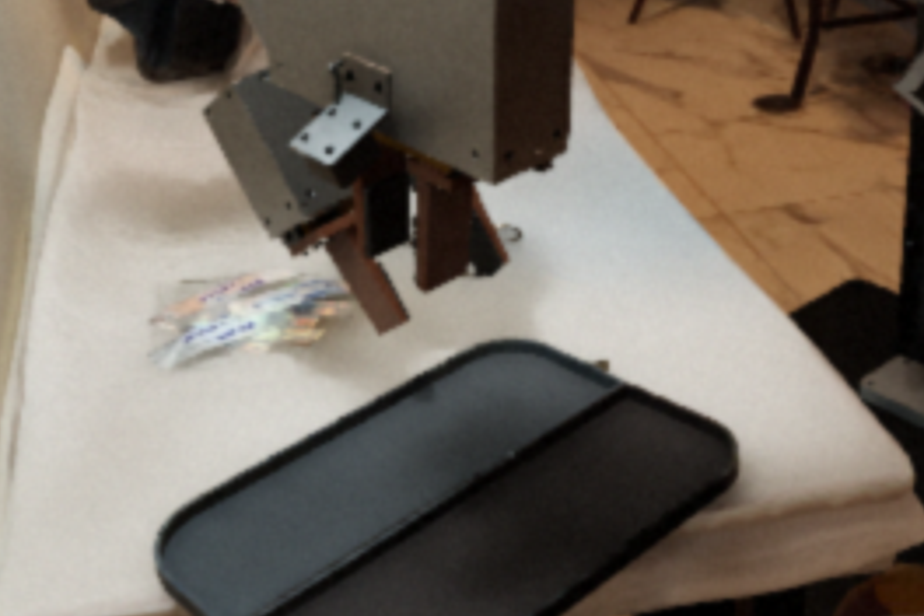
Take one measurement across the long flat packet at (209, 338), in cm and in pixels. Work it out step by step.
Real span ≈ 9.3 cm
Opposite edges: (151, 360), (289, 308)
Span in pixels = √((289 − 151)² + (360 − 308)²) = 147 px
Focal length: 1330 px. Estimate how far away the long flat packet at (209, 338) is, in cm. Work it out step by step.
Depth = focal length × real span ÷ span in pixels = 1330 × 9.3 ÷ 147 = 84.1 cm
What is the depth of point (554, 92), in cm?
51.7
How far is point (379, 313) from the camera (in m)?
0.73
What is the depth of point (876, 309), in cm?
149.9
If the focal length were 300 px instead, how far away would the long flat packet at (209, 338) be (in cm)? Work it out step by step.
Depth = focal length × real span ÷ span in pixels = 300 × 9.3 ÷ 147 = 19.0 cm
